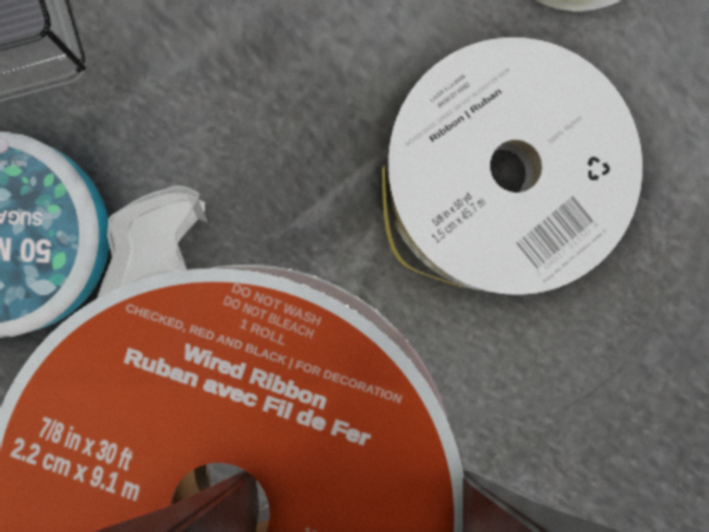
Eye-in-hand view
Depth to the white ribbon spool located at x=529, y=115, please. Answer in a sentence. -> The distance between the lens and the white ribbon spool located at x=529, y=115 is 0.241 metres.
Which sits in front relative to the camera, the spot at x=273, y=299 or the spot at x=67, y=259? Answer in a sentence. -> The spot at x=273, y=299 and the spot at x=67, y=259 differ in depth, and the closer of them is the spot at x=273, y=299.
depth of the spot at x=262, y=319
Answer in a sentence. -> From the look of it, the spot at x=262, y=319 is 0.122 metres from the camera.
Depth estimate for the spot at x=465, y=237, please. Answer in a sentence. -> The camera sees the spot at x=465, y=237 at a depth of 0.239 metres.
